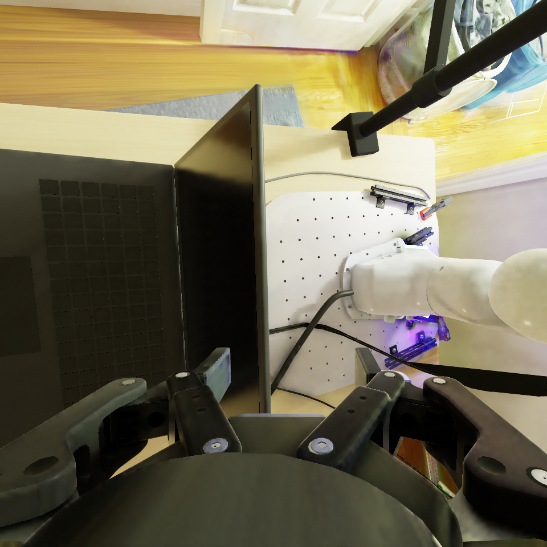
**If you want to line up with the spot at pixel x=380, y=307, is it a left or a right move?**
right

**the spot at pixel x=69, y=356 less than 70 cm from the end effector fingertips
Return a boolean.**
true

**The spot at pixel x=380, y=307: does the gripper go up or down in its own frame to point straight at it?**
down

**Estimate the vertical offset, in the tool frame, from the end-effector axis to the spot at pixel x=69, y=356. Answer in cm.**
down: 5.8

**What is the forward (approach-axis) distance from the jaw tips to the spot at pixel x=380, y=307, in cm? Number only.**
38.2

